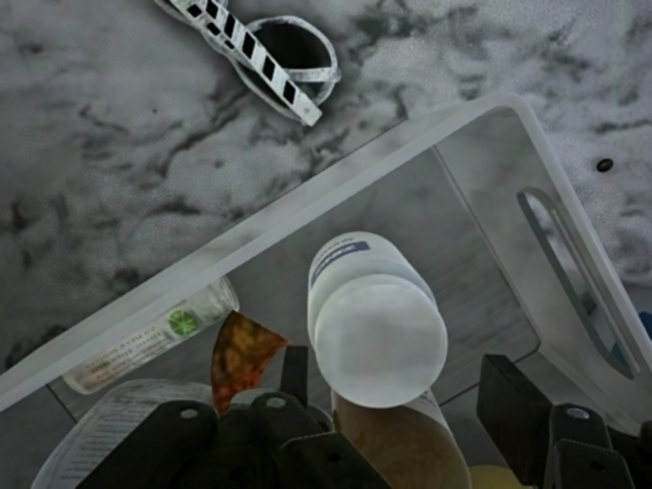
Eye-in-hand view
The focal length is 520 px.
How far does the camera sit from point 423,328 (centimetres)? Approx. 18.1 centimetres
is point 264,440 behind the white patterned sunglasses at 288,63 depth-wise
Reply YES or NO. NO
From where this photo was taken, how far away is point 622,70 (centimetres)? Approx. 26.5 centimetres
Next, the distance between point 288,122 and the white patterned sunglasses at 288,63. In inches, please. Approx. 1.1 inches
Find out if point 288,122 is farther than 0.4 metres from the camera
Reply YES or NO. NO
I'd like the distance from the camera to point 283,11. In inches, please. Approx. 10.0 inches
